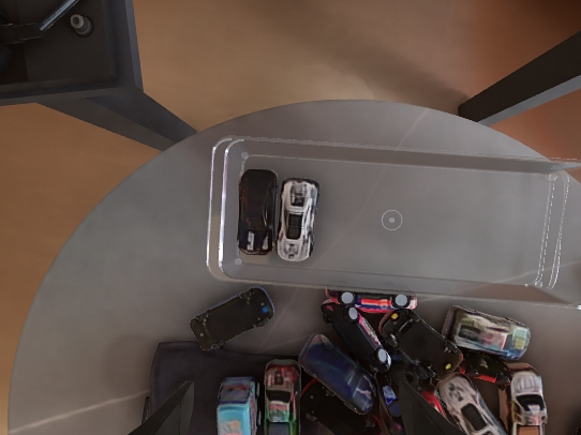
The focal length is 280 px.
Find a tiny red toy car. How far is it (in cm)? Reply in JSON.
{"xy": [473, 362], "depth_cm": 21.9}
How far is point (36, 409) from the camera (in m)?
0.24
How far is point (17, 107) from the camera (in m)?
0.62
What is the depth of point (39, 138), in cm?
62.0
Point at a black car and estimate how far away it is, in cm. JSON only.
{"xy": [250, 239], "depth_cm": 21.5}
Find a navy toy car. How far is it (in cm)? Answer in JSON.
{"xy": [334, 364], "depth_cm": 20.9}
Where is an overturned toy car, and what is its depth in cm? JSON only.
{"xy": [429, 356], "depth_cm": 21.5}
